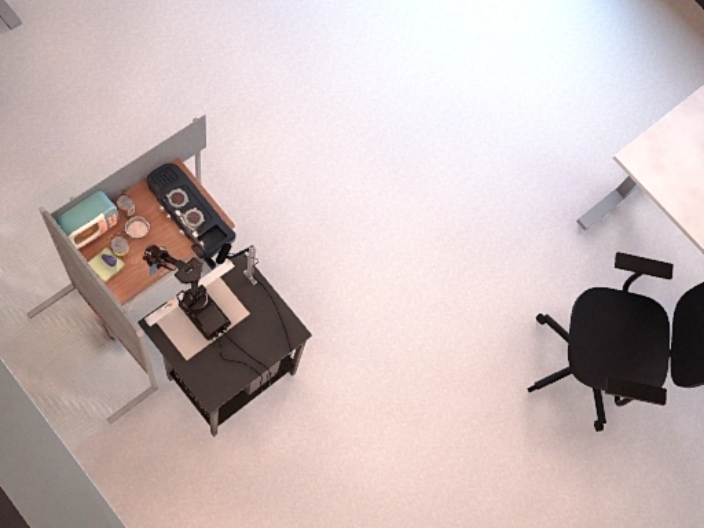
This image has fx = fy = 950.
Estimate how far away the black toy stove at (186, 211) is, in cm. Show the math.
Real span ≈ 16.7 cm
Edges: (174, 222), (204, 197)
Span in pixels = √((204 - 174)² + (222 - 197)²) = 39 px
Depth = focal length × real span / span in pixels = 950 × 16.7 / 39 = 406.8 cm
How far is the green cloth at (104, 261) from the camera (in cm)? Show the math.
Real span ≈ 11.3 cm
Edges: (98, 254), (115, 274)
Span in pixels = √((115 - 98)² + (274 - 254)²) = 26 px
Depth = focal length × real span / span in pixels = 950 × 11.3 / 26 = 412.9 cm
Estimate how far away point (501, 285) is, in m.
4.849
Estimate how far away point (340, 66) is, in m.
5.172
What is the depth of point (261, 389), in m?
4.129
